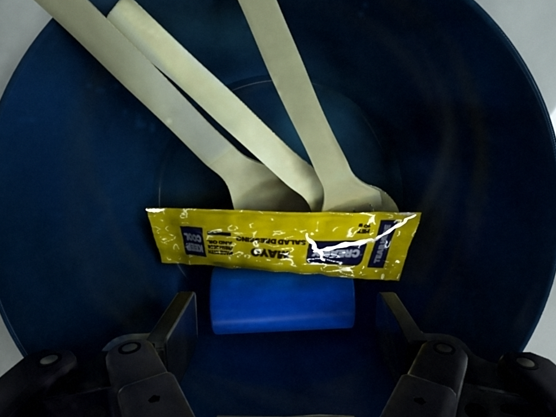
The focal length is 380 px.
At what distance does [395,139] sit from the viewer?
0.535ft

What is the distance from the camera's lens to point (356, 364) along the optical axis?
6.29 inches

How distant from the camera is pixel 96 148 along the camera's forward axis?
0.138m

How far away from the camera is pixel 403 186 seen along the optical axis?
17.0 centimetres

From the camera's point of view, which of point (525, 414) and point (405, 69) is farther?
point (405, 69)

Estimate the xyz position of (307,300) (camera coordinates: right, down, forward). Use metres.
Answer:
(0.012, 0.037, 0.155)

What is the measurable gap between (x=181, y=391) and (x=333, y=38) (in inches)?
4.68

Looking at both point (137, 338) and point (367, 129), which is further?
point (367, 129)

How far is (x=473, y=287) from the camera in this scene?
0.138 metres

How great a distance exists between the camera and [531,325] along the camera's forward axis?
119 millimetres

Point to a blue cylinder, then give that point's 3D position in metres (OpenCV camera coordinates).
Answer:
[261,299], at (-0.007, 0.037, 0.155)

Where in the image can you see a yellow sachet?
(351, 241)

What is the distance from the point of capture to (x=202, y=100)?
0.121 m

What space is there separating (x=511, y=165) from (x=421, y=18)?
54 millimetres

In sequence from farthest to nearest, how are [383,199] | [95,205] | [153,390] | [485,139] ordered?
[383,199]
[95,205]
[485,139]
[153,390]

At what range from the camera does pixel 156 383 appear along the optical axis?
0.273ft

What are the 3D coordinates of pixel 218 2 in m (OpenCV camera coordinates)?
(-0.018, -0.064, 0.117)

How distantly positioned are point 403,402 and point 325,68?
0.122 meters

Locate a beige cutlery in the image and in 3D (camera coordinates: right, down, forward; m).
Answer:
[320, 144], at (0.014, -0.021, 0.125)

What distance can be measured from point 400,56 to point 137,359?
0.403 ft
